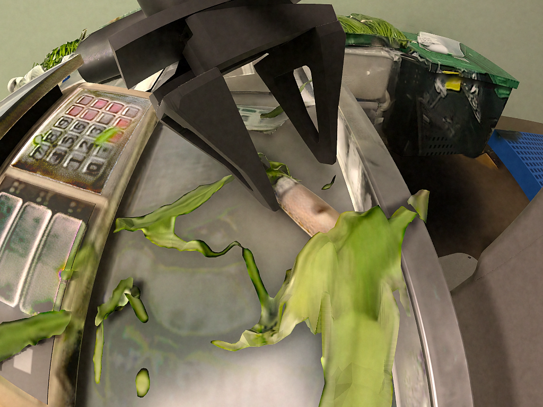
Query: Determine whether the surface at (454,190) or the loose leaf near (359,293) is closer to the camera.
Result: the loose leaf near (359,293)
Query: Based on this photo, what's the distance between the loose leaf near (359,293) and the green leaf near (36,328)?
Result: 17.5cm
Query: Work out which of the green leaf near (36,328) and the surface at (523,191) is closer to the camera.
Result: the green leaf near (36,328)
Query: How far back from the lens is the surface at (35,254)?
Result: 10.6cm
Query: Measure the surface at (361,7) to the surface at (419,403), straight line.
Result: 169.8cm
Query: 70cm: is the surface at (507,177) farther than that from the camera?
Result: yep
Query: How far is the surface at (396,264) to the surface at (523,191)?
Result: 191.8cm
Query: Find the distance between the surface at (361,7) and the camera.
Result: 109.8cm
